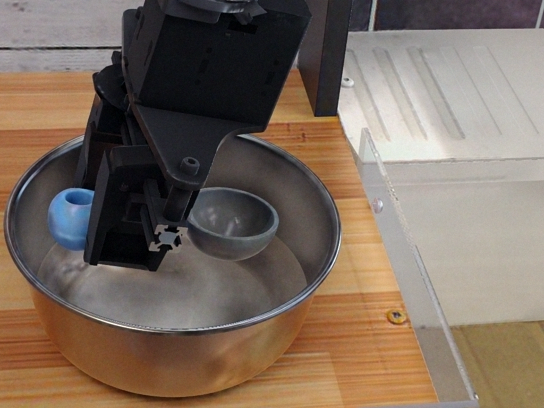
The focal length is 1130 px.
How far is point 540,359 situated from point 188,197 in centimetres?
31.9

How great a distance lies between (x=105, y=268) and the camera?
44.9cm

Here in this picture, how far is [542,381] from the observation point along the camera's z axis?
1.925 ft

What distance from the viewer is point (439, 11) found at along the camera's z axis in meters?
0.62

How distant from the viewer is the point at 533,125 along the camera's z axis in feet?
1.82

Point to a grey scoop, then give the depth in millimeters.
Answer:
(238,212), 436 millimeters

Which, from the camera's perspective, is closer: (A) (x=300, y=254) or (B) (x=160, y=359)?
(B) (x=160, y=359)

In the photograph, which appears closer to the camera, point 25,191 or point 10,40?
point 25,191

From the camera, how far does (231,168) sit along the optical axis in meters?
0.45

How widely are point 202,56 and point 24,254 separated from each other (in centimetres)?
10.7

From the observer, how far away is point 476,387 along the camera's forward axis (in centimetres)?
58.0

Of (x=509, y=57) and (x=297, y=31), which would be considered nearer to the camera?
(x=297, y=31)

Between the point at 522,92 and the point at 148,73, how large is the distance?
0.921 ft

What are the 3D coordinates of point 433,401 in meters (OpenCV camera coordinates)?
(0.058, 0.071, 0.408)

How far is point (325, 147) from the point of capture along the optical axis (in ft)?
1.73

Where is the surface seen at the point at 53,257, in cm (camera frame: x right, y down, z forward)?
(-8.5, 2.1, 43.6)

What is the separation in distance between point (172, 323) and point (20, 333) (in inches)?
2.22

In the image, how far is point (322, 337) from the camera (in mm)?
429
